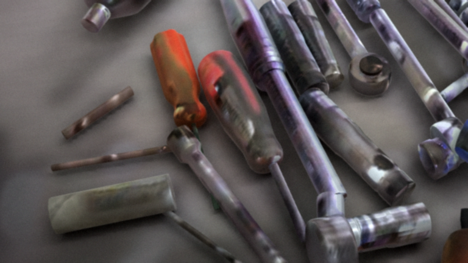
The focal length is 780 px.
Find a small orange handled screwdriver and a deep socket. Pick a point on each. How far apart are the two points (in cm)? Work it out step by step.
Small orange handled screwdriver: at (170, 73), depth ≈ 51.2 cm
Deep socket: at (348, 141), depth ≈ 47.3 cm
Gap in the image plane ≈ 11.9 cm
Depth gap = 51.2 − 47.3 = 3.9 cm
Total distance = √(gap in the image plane² + depth gap²) = √(11.9² + 3.9²) = 12.5 cm
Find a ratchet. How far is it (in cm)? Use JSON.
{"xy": [375, 72], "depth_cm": 50.0}
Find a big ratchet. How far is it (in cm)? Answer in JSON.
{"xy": [326, 234], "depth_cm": 42.1}
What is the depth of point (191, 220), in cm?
47.9
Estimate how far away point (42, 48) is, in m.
0.57
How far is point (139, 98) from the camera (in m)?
0.53
